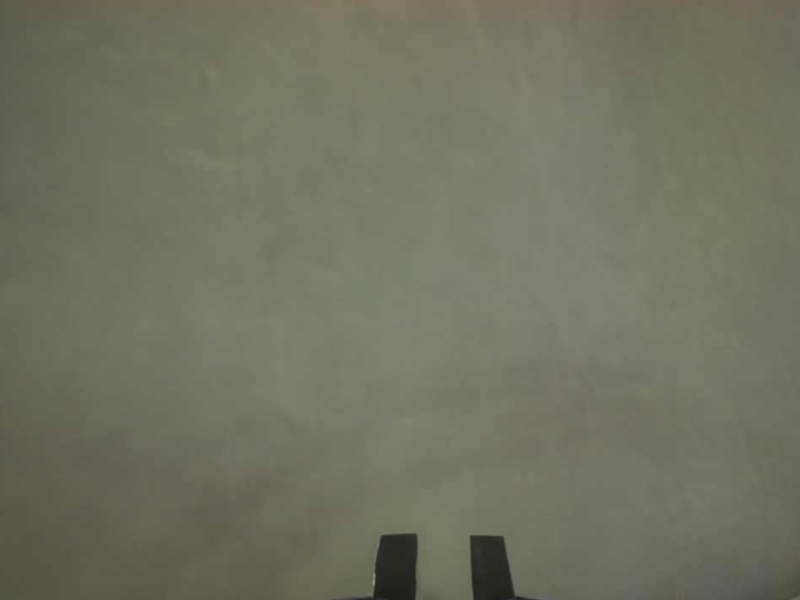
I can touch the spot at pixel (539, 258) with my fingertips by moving 3.2 cm to the right, 6.4 cm up and 10.0 cm forward.
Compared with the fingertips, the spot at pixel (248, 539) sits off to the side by 5.0 cm to the left.
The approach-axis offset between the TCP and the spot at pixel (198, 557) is 3.7 cm.
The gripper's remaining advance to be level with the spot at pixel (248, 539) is 4.4 cm.
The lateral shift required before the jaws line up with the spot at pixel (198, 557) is 6.1 cm to the left.
